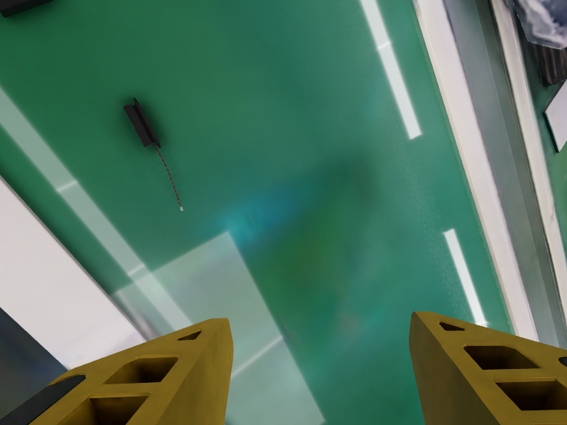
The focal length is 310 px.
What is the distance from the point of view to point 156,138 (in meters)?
0.206

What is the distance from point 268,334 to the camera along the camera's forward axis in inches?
10.35

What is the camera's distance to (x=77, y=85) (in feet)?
0.638

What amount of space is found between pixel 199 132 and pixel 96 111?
59 millimetres

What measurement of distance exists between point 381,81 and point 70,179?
26.2cm

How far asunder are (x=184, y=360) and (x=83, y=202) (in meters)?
0.170

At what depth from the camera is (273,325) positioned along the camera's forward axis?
10.39 inches

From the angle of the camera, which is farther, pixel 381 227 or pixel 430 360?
pixel 381 227

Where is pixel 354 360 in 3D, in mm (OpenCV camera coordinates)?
(71, 147, 307)

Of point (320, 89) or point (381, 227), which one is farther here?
point (381, 227)

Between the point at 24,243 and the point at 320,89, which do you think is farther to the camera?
the point at 320,89

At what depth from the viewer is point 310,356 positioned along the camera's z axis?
0.929 feet

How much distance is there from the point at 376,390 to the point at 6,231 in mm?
334

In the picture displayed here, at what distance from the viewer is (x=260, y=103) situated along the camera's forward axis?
243 mm

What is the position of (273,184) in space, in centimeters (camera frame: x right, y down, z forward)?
(-0.7, -2.3, 25.3)

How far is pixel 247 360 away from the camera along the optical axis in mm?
256

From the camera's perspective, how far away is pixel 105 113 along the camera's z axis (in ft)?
0.661
